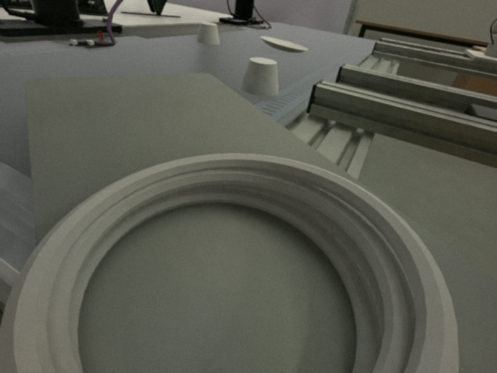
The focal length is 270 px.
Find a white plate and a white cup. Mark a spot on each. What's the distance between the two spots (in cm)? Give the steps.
White plate: pixel (288, 48), depth ≈ 54.8 cm
White cup: pixel (210, 34), depth ≈ 52.9 cm
Difference in the image plane ≈ 15.8 cm
Depth difference = 54.8 - 52.9 = 1.9 cm
Straight-line distance = √(difference in the image plane² + depth difference²) = √(15.8² + 1.9²) = 15.9 cm
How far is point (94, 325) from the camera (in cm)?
7.8
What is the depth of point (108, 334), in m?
0.077
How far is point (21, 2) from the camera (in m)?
0.609
